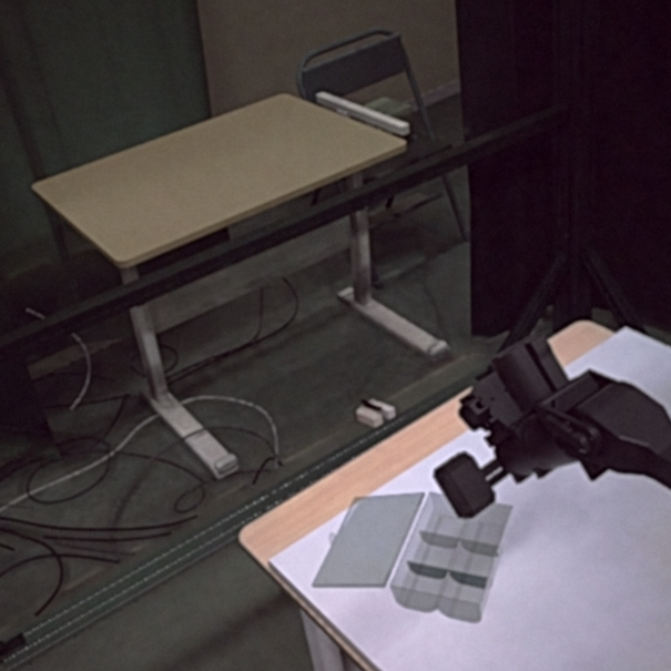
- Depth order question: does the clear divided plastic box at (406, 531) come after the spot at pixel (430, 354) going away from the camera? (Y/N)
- N
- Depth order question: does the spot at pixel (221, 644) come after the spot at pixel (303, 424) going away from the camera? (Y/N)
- N
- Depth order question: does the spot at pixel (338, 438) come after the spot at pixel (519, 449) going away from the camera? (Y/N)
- Y
